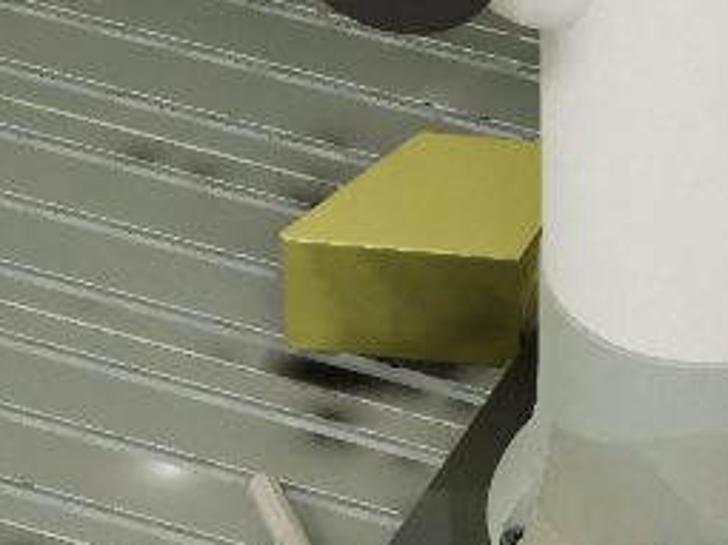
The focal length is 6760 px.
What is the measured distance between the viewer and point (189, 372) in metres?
2.781

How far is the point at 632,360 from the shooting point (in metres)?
2.553

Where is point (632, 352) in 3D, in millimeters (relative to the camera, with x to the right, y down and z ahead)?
(101, 30, 2553)

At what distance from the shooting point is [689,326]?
8.322 ft

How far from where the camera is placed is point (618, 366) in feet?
8.397

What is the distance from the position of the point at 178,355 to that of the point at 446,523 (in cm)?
16.8

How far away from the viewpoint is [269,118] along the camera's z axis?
2902 millimetres

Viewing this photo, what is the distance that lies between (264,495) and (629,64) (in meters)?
0.325

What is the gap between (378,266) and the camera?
2.750 meters

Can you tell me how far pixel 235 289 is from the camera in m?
2.819

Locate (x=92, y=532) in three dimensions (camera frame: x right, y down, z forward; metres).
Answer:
(-0.109, 0.104, 2.711)

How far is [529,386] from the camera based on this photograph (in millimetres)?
2743
